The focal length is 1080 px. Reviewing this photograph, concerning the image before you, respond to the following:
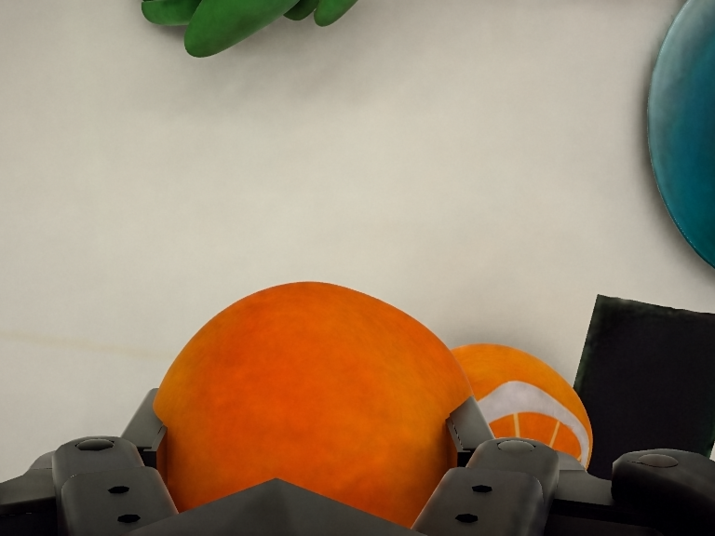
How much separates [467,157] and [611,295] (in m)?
0.061

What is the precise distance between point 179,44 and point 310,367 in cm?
14.2

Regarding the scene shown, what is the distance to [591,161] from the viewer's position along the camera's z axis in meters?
0.307

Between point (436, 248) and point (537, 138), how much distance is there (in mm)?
42

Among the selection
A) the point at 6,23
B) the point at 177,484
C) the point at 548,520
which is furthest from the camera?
the point at 6,23

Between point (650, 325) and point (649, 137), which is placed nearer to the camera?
point (649, 137)

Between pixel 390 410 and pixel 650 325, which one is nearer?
pixel 390 410

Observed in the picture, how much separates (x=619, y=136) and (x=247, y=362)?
0.176 metres

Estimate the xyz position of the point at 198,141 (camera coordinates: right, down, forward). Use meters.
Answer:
(-0.042, -0.034, 0.287)

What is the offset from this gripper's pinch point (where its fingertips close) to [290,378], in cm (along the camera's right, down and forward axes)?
(-0.2, -1.5, -3.7)

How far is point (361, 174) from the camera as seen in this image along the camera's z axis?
297mm

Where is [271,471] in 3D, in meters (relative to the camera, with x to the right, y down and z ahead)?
(-0.013, 0.030, 0.160)

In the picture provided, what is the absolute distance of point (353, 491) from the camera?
16.1 centimetres

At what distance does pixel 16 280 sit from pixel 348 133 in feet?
0.321

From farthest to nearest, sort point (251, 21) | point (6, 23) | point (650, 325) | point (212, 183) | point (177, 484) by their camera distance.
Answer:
point (650, 325)
point (212, 183)
point (6, 23)
point (251, 21)
point (177, 484)

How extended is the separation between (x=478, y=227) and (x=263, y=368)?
153mm

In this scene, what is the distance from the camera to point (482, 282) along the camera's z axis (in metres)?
0.312

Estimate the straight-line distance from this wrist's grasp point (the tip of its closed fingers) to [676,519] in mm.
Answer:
79

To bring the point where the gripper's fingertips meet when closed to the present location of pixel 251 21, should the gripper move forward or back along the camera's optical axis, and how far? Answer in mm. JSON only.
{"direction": "forward", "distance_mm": 40}

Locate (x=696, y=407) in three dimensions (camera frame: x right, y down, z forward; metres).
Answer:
(0.104, 0.043, 0.335)

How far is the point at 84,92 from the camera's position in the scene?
278 mm

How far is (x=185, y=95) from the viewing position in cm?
28.3

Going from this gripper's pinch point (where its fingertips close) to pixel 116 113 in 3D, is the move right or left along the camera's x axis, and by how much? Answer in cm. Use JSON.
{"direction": "left", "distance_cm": 5.5}

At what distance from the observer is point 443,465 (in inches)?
6.81

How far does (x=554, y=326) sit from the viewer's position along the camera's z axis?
319 millimetres

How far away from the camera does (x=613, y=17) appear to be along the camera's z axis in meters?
0.297
